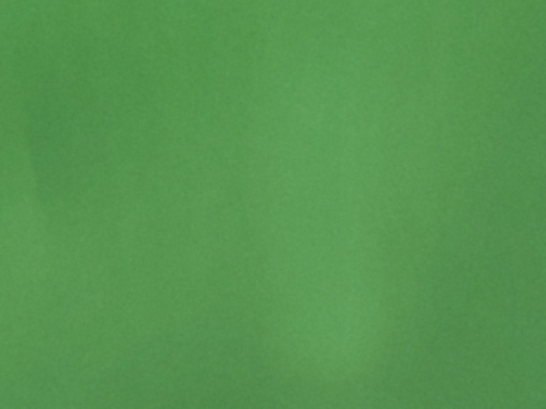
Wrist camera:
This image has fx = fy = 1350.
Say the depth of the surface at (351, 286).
10.1 cm
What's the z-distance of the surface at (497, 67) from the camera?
8.7 cm
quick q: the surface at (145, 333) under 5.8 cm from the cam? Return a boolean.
False
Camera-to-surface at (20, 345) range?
9.1 cm
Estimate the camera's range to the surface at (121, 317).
9.6 cm
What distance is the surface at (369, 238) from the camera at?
9.8 cm
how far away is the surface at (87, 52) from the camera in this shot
8.2 cm
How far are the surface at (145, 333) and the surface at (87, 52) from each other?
2.5 cm
